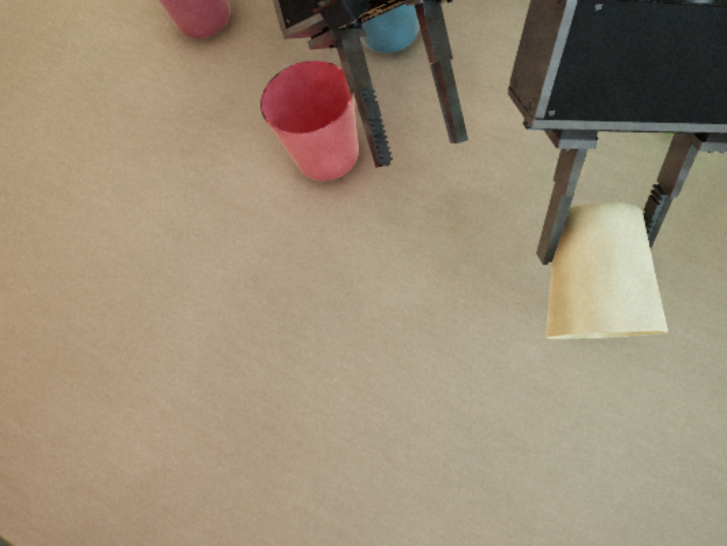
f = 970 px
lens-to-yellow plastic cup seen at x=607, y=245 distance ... 0.60 meters
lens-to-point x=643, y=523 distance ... 0.65 meters
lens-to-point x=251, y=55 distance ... 0.94 meters
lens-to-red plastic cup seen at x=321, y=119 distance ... 0.86 meters
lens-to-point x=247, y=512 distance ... 0.71 meters
